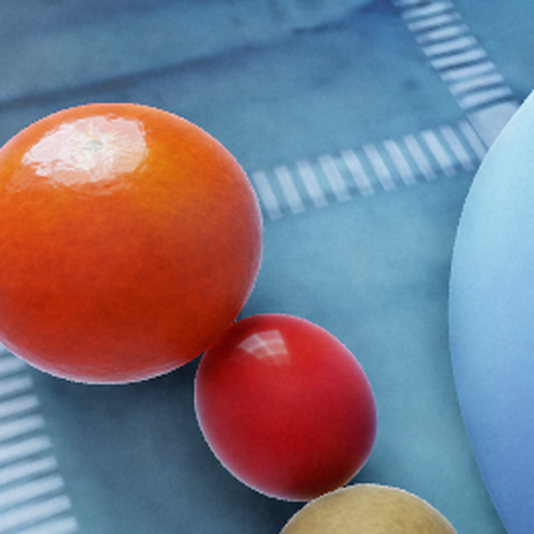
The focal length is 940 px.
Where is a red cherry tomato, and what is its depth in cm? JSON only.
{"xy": [326, 423], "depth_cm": 12.5}
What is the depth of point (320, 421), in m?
0.125
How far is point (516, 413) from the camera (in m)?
0.135
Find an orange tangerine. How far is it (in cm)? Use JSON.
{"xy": [146, 245], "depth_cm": 12.0}
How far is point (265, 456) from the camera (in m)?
0.126
